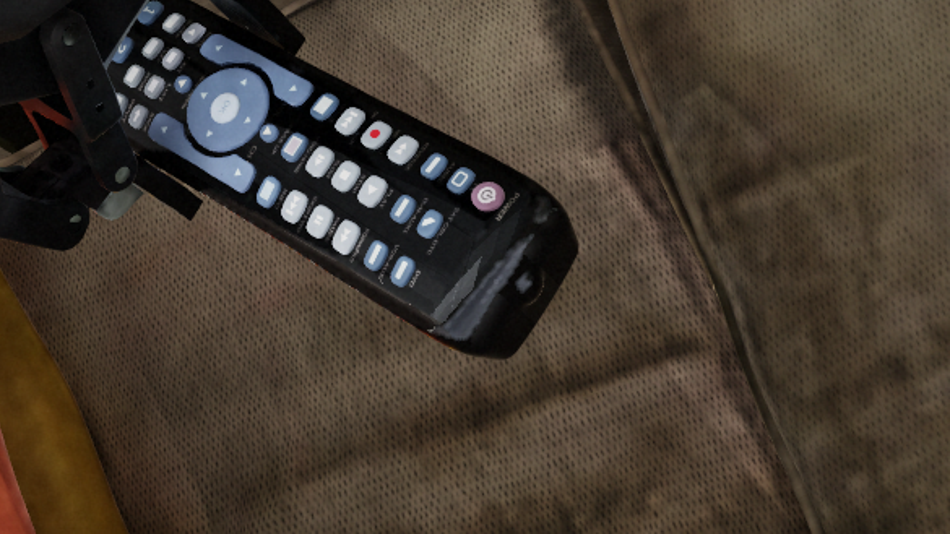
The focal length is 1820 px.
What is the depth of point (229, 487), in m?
0.806
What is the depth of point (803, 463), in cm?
71.3
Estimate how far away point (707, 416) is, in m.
0.736
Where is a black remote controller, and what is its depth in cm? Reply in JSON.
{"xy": [406, 192], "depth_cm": 48.1}
